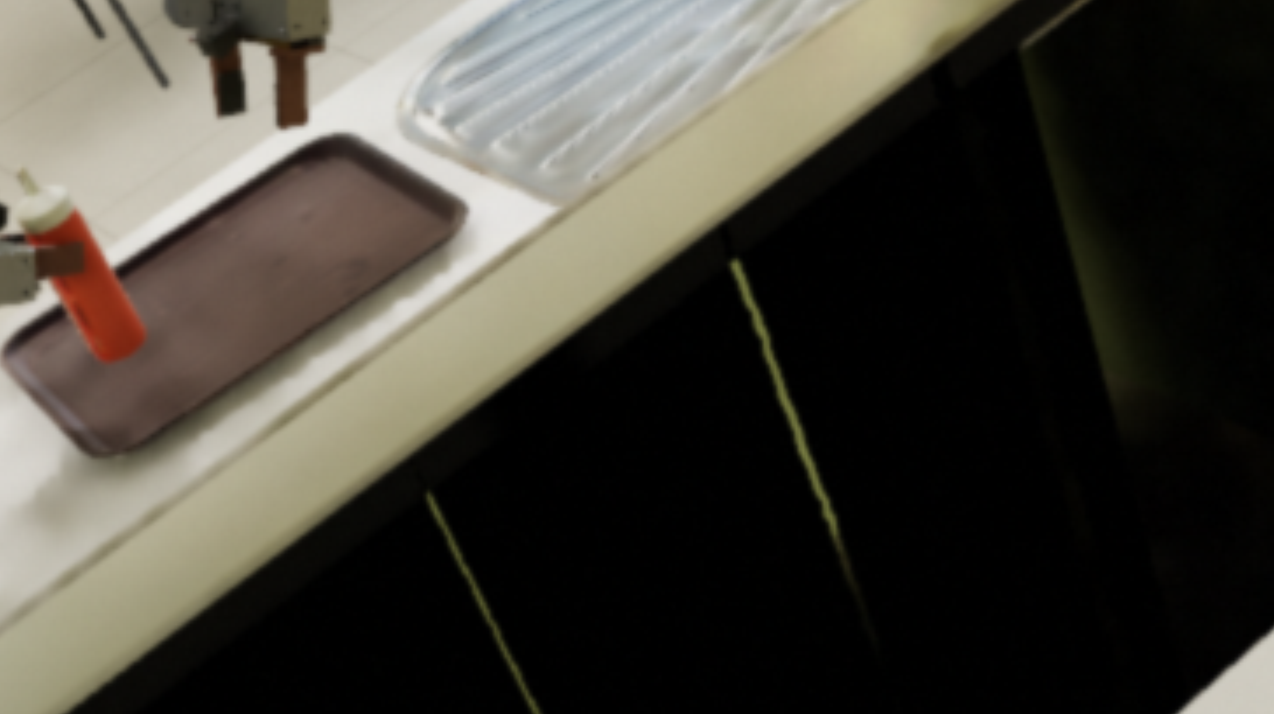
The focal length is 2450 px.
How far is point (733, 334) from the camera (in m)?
2.139
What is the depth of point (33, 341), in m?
2.350
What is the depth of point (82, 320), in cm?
214.0
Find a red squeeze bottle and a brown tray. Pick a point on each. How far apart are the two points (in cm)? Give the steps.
Red squeeze bottle: at (106, 334), depth ~ 214.7 cm
Brown tray: at (334, 208), depth ~ 234.3 cm
Offset across the image ~ 23.3 cm
Depth offset = 234.3 - 214.7 = 19.6 cm
Distance = sqrt(offset across the image**2 + depth offset**2) = sqrt(23.3**2 + 19.6**2) = 30.4 cm
